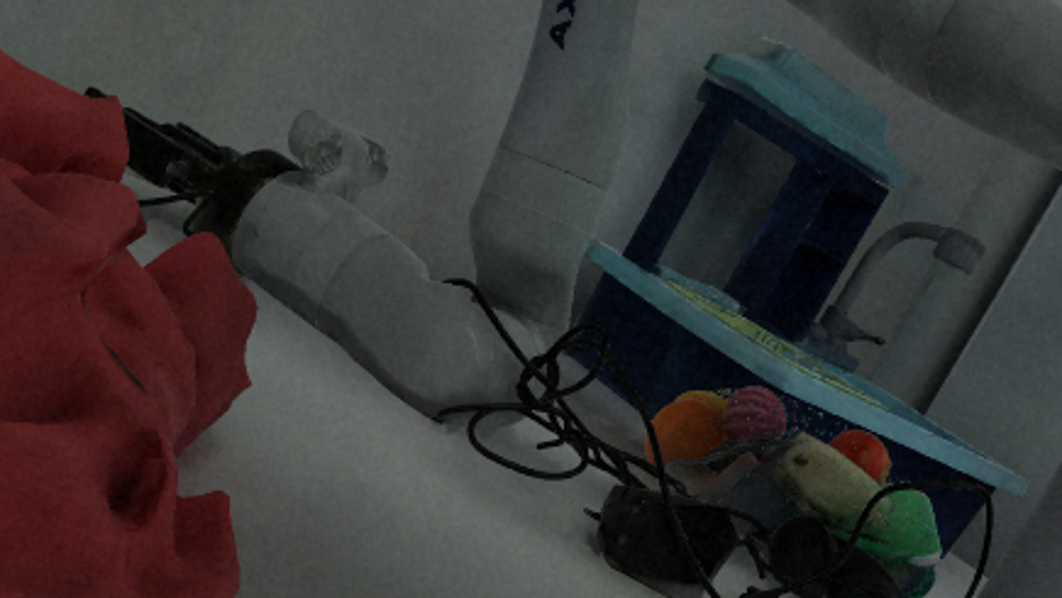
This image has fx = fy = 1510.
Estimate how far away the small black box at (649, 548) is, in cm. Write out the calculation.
True span ≈ 3.7 cm
Edges: (610, 566), (677, 537)
Apparent span = √((677 − 610)² + (566 − 537)²) = 73 px
Depth = focal length × true span / apparent span = 1510 × 3.7 / 73 = 76.5 cm
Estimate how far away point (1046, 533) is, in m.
0.635
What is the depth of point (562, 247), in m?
0.857
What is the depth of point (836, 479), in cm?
99.2
